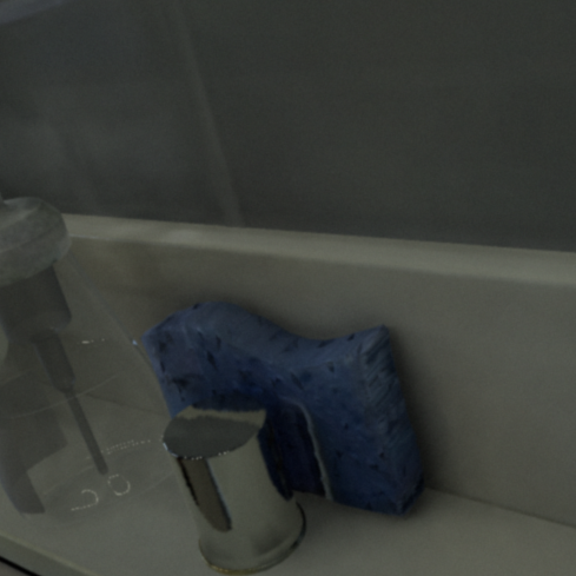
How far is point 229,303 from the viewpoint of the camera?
34.8 cm

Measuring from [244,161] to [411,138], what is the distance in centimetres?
7.7

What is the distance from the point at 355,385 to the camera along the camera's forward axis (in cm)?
29.7

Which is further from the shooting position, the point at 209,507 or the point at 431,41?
the point at 209,507

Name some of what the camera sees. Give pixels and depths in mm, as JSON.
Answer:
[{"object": "soap dispenser", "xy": [45, 365], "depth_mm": 335}, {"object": "blue sponge", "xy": [338, 447], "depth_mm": 321}, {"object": "metal sink fitting cap", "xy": [245, 472], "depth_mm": 301}]

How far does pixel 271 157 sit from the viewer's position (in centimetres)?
32.1

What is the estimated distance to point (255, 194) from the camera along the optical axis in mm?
336

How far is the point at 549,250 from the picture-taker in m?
0.268

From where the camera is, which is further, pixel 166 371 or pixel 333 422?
pixel 166 371

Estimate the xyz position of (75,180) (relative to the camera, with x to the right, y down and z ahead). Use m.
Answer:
(-0.098, -0.049, 0.402)

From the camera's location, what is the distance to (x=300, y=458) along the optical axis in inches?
13.32

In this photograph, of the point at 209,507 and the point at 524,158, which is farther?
the point at 209,507

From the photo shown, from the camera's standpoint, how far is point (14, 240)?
31.7 cm

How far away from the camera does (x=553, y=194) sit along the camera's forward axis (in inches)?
10.16

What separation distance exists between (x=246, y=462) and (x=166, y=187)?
0.129 meters

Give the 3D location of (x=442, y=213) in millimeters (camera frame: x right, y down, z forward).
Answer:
(52, -25, 286)

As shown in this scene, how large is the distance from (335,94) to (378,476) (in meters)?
0.140

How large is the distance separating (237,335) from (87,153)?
11.9 centimetres
